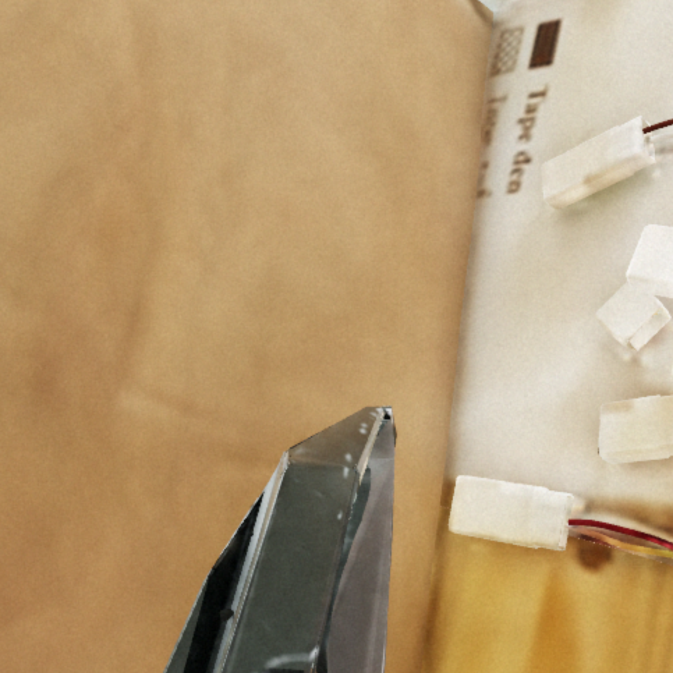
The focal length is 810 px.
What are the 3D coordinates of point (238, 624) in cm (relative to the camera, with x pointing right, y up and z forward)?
(-0.7, -2.1, 5.8)

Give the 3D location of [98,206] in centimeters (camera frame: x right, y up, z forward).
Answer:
(-4.3, 2.3, 16.4)

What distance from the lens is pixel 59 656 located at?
14.9cm

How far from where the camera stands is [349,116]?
22.1 cm

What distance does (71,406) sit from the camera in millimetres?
157

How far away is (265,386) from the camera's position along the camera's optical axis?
202 millimetres

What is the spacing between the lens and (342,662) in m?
0.060

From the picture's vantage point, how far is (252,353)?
203 millimetres

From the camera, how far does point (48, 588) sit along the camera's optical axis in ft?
0.488

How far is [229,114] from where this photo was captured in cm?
19.9

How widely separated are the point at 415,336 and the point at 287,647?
0.571 ft

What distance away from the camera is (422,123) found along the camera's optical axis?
0.240m

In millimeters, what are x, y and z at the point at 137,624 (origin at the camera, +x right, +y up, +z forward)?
(-40, -60, 166)
